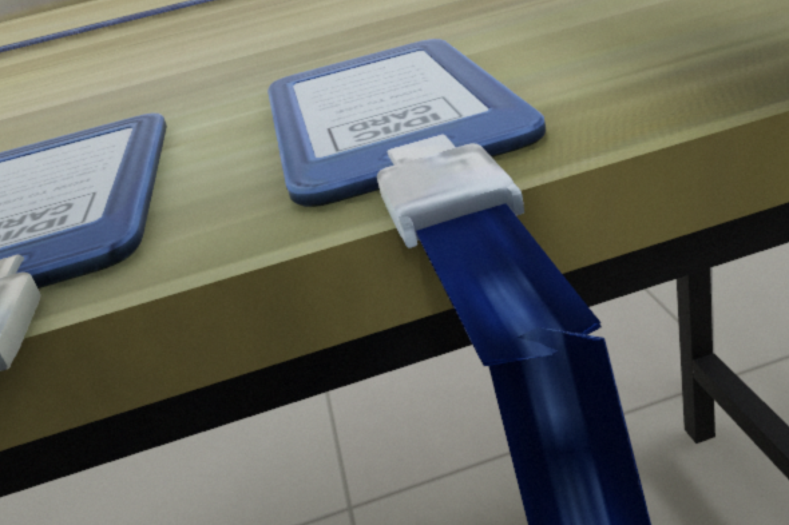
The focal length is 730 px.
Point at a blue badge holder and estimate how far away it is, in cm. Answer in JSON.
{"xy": [348, 144], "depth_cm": 19.9}
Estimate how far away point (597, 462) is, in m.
0.112
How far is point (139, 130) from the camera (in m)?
0.249
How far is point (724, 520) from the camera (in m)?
0.895
